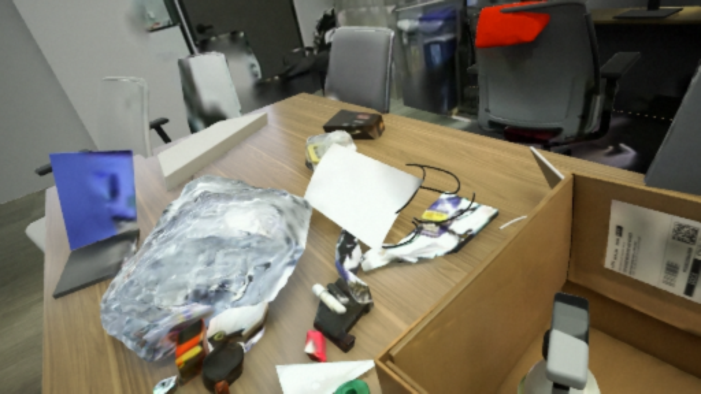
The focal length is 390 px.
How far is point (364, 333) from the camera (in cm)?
66.6
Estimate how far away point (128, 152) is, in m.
1.03
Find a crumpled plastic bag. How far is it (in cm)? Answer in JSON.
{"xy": [230, 226], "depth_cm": 61.0}
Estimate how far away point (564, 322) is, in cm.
31.5
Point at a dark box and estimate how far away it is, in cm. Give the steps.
Pixel: (352, 123)
Edges: (327, 121), (384, 128)
Size in the image = √((384 - 327)² + (128 - 121)²) = 57 px
Real size ≈ 21.3 cm
Depth = focal length × real size / size in the image = 390 × 21.3 / 57 = 145.7 cm
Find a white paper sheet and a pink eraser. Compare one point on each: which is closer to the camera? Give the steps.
White paper sheet: at (355, 207), depth ≈ 85.0 cm
Pink eraser: at (318, 342), depth ≈ 63.8 cm
Depths: 63.8 < 85.0
Answer: pink eraser
